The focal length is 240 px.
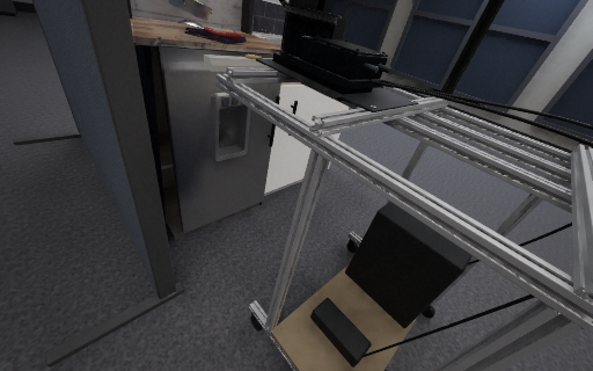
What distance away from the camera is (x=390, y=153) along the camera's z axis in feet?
5.72

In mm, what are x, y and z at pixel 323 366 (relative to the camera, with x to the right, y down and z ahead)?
(59, 396, 526)

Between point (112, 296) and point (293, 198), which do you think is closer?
point (112, 296)

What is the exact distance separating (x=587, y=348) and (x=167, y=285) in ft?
4.36

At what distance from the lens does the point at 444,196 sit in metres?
1.40

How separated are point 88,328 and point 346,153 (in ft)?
2.39

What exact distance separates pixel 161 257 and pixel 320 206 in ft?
2.27

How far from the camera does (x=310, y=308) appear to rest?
0.62m

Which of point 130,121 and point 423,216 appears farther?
point 130,121

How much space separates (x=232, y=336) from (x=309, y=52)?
66.9cm

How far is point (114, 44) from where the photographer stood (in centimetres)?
30.2

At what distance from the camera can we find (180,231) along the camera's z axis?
2.656 ft

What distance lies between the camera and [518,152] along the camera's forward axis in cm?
39.8

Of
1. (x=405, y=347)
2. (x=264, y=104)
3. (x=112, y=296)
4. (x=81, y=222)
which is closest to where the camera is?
(x=264, y=104)

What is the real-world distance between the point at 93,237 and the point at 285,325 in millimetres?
663

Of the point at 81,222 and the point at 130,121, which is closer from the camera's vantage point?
the point at 130,121

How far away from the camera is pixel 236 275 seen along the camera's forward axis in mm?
753

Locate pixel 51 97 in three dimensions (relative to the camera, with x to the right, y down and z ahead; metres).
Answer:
(-1.436, -0.513, 1.413)

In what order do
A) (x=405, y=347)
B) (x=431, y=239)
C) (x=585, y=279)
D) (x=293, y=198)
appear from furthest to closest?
(x=293, y=198) → (x=405, y=347) → (x=431, y=239) → (x=585, y=279)

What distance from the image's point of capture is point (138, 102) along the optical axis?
1.161 ft

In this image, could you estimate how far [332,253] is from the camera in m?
0.90

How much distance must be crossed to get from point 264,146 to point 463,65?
579 mm

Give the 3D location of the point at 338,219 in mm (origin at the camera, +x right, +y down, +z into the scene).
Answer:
(185, 150, 1056)
